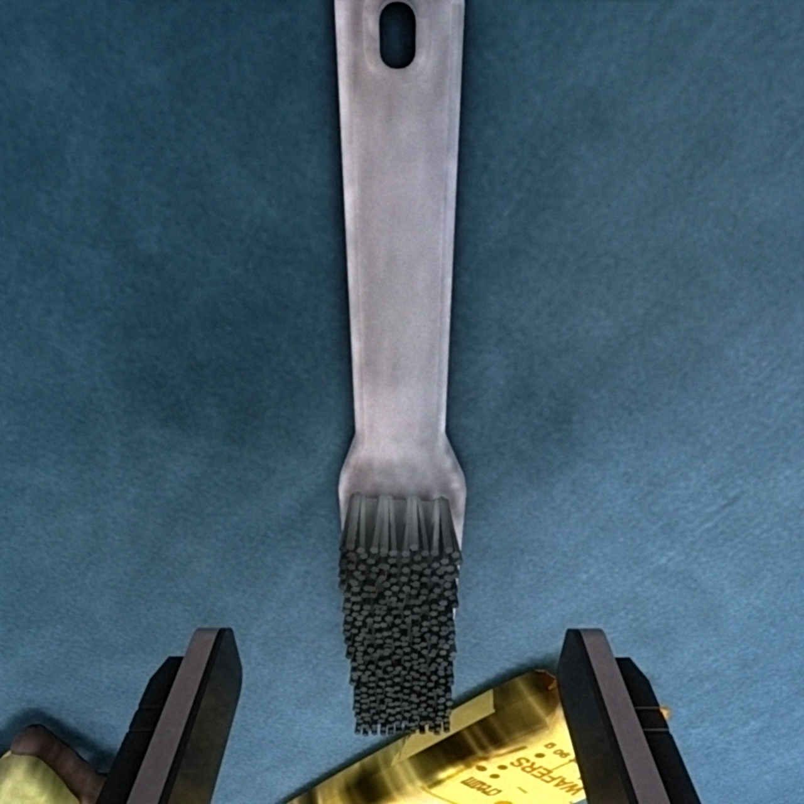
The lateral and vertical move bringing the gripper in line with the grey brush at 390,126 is 0.002 meters to the left and 0.103 meters up.
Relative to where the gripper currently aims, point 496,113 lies 0.021 meters to the right and 0.105 meters up.
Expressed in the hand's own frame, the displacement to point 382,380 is 0.004 meters to the left, 0.047 meters up and 0.040 meters forward.
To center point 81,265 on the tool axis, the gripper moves 0.077 meters to the left and 0.073 meters up.
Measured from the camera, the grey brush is 0.104 meters away.
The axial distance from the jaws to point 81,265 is 0.051 meters.
